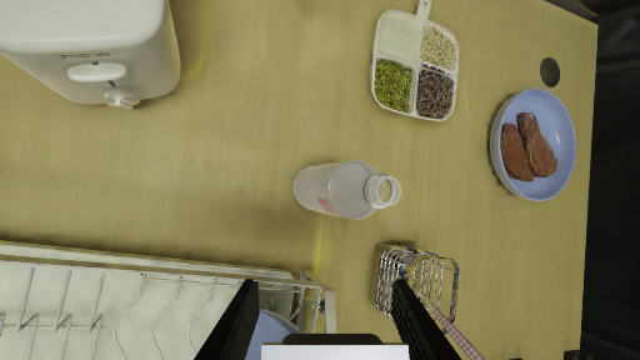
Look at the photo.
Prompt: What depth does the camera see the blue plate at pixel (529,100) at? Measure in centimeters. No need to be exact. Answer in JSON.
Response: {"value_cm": 61}

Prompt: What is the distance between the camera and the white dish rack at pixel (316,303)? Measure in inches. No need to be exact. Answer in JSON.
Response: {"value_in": 14}

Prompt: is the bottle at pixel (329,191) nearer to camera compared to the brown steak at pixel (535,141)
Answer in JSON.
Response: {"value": true}

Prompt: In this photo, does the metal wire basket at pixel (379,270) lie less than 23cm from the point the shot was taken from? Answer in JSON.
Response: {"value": false}

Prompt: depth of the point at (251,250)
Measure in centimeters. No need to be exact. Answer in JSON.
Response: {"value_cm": 42}

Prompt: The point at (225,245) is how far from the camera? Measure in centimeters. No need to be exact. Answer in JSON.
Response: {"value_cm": 41}

